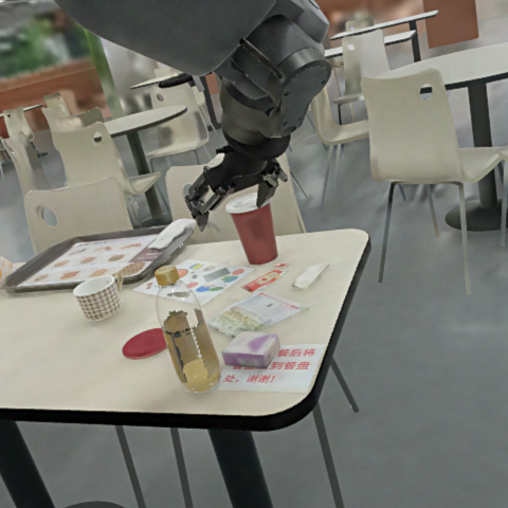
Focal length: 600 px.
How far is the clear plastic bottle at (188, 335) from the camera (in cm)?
79.1
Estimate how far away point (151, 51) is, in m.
0.42
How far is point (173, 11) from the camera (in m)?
0.40
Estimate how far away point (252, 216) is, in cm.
113.3
